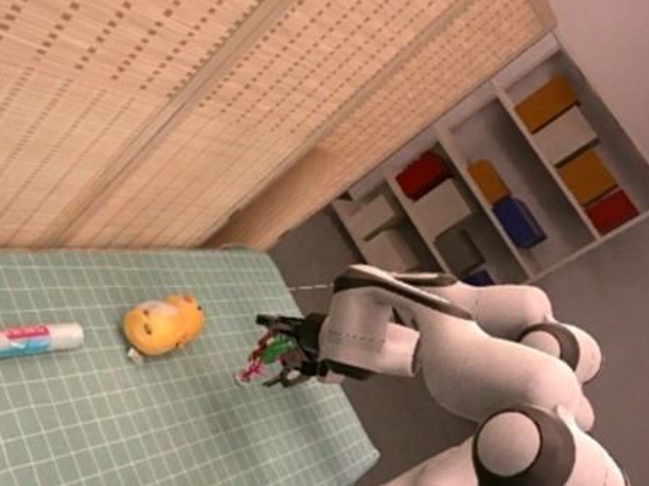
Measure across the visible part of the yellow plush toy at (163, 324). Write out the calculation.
Real size: about 10.7 cm
Edge pixels: (156, 300), (171, 348)
Size in the image = sqrt((171 - 156)^2 + (348 - 300)^2) = 50 px
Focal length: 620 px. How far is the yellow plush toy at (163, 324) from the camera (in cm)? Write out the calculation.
Depth = focal length * real size / size in the image = 620 * 10.7 / 50 = 132.7 cm
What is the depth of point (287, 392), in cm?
162.6
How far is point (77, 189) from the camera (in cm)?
114.8
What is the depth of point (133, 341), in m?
1.265
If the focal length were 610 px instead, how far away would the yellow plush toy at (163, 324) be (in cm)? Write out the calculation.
Depth = focal length * real size / size in the image = 610 * 10.7 / 50 = 130.5 cm
